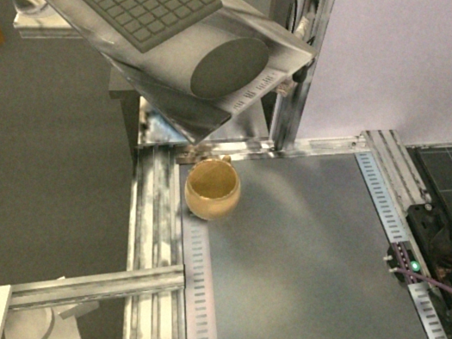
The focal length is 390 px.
**Measure the dark grey oval disc for me, longest side. A rough figure will do.**
~10 cm

**What's the distance from my viewpoint to the dark grey oval disc? A rough figure will do.**
~41 cm

**depth from camera for the tan mug near [203, 192]
A rough figure will do.**
~75 cm

**Hey, how wide's the tan mug near [203, 192]? A rough figure will do.**
~10 cm

**What gripper opening do I need for the dark grey oval disc? A rough figure will do.**
~5 cm

